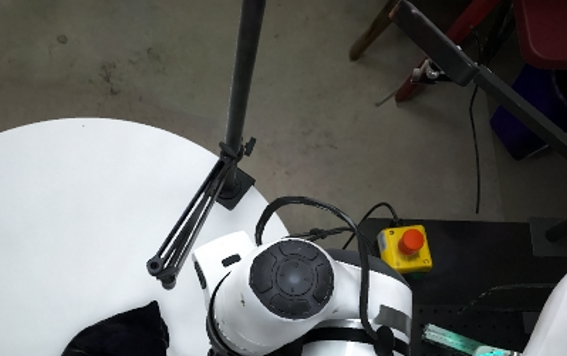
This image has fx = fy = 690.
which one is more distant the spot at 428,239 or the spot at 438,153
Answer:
Looks like the spot at 438,153.
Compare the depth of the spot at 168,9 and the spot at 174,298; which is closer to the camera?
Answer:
The spot at 174,298 is closest.
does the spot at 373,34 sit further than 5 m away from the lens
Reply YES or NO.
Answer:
NO
